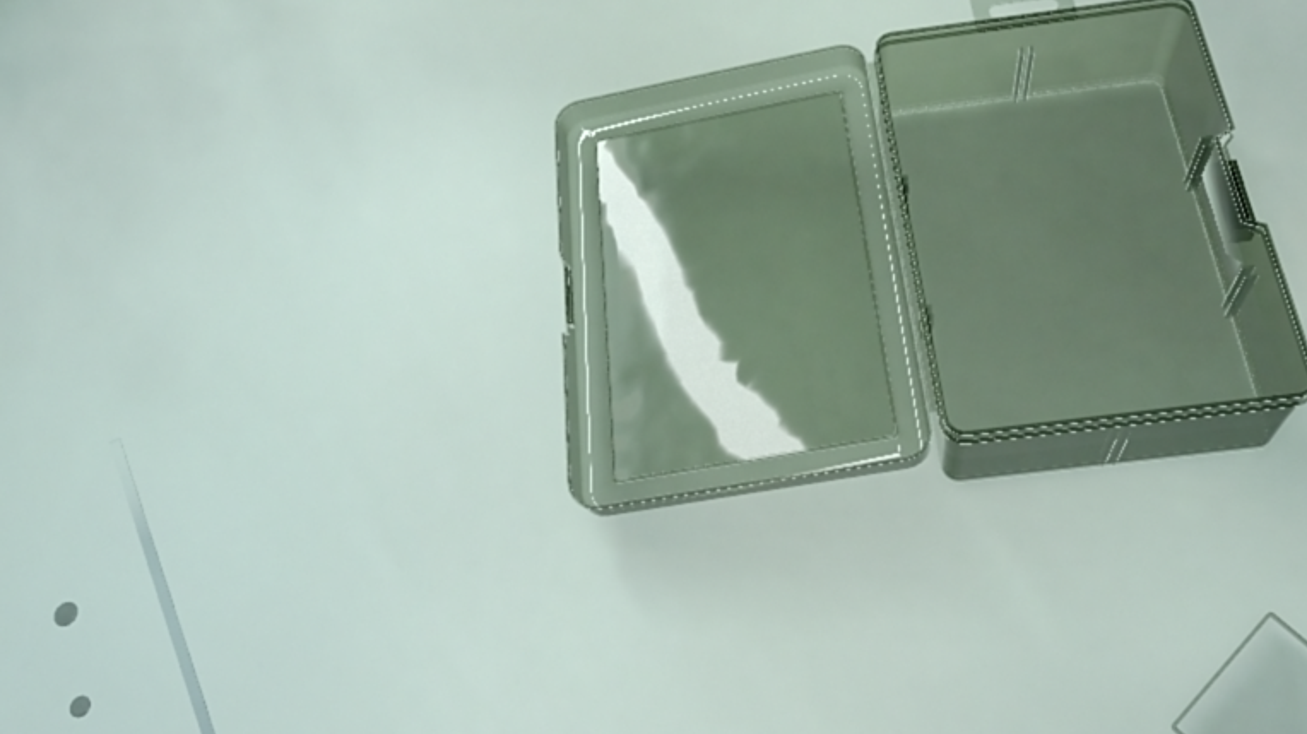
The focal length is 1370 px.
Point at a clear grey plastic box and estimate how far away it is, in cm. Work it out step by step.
Pixel: (758, 245)
Endpoints: (564, 282), (1250, 204)
Size in the image = sqrt((1250 - 564)^2 + (282 - 204)^2) = 690 px
True size: about 23.5 cm
Distance = focal length * true size / size in the image = 1370 * 23.5 / 690 = 46.7 cm
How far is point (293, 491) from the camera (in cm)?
48.6
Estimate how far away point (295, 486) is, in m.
0.487
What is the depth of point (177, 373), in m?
0.515
